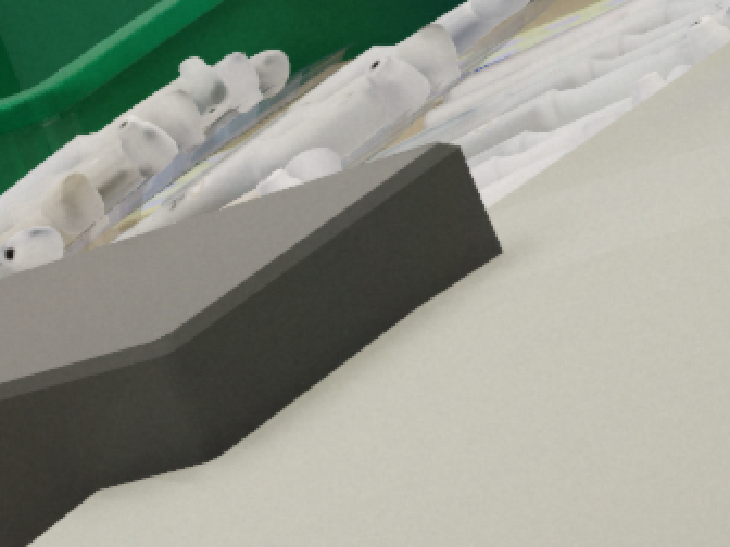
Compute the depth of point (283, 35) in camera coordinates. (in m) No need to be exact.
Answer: The camera is 3.0 m from point (283, 35).
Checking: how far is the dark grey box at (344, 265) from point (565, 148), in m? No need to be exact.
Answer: Somewhere around 0.4 m.
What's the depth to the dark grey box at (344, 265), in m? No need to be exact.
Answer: Looks like 1.7 m.
